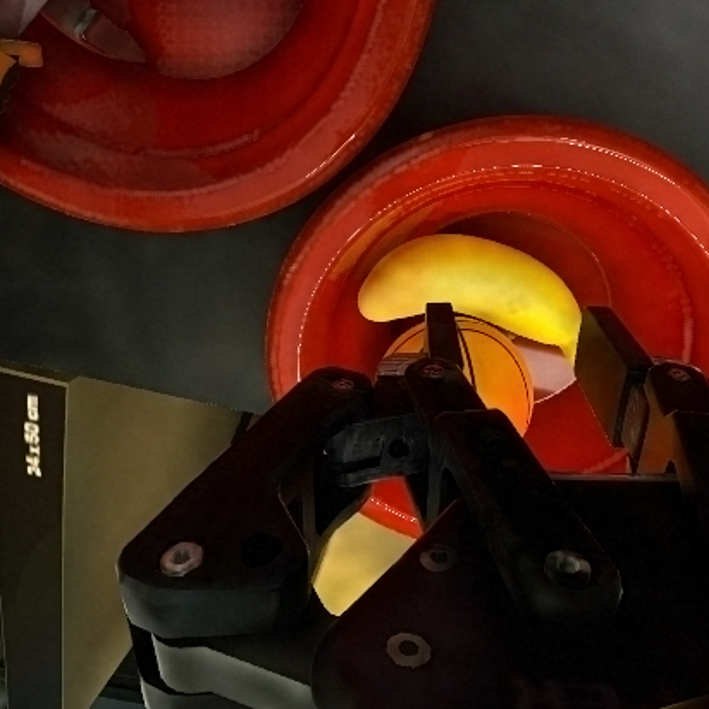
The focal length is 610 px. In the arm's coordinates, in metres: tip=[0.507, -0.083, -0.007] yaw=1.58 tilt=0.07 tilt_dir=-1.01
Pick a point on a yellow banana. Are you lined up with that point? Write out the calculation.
Yellow banana: pixel (539, 315)
Spot straight below the gripper: (496, 262)
Offset right in the image ≈ 0.018 m
Offset up in the image ≈ -0.018 m
Image right, in the arm's axes = (cos(yaw), sin(yaw)) = (cos(1.58), sin(1.58)) = (-0.009, 1.000)
Image up, in the arm's axes = (-sin(yaw), cos(yaw)) = (-1.000, -0.009)
Move = offset right × image right + offset up × image up = 0.018 × (-0.009, 1.000) + (-0.018) × (-1.000, -0.009) = (0.018, 0.018) m
Target = tip + move = (0.507, -0.083) + (0.018, 0.018) = (0.525, -0.065) m
Length of the move = √(0.018² + 0.018²) = 0.025 m
Lined up (within 0.02 m)? 0.025 ≥ 0.02, so no
